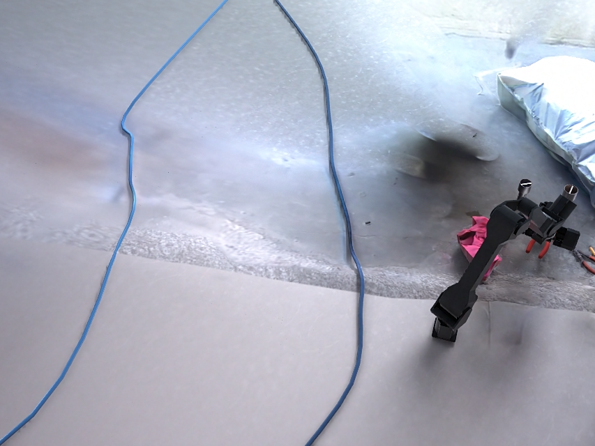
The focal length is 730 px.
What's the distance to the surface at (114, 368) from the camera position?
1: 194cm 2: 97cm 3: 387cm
1
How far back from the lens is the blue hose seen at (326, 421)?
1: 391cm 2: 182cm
2
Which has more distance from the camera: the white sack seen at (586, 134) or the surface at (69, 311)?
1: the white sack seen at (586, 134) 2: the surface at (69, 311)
1
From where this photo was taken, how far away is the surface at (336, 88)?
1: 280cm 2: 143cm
1
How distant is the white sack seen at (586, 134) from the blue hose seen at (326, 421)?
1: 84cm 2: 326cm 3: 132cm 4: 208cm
3
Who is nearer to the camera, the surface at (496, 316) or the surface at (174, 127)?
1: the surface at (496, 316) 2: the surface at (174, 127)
1
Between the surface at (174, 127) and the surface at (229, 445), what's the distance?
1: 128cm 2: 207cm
1
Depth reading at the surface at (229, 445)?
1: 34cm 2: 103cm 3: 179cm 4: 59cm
3
